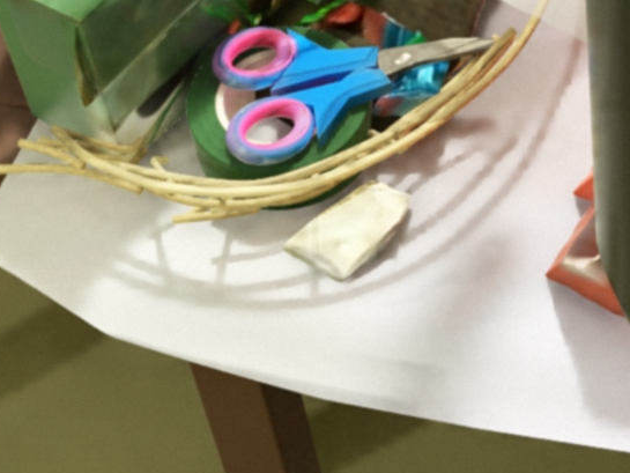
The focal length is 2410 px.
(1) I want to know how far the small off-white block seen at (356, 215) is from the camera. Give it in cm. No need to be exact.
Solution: ~104 centimeters
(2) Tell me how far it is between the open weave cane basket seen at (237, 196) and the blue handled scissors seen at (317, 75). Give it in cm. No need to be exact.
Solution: ~7 centimeters
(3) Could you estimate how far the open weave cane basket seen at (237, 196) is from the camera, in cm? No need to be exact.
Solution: ~101 centimeters
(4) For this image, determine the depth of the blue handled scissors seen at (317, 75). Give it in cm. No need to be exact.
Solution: ~105 centimeters
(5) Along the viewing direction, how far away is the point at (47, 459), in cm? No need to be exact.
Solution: ~167 centimeters
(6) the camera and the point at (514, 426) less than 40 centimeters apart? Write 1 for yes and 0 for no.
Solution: 0
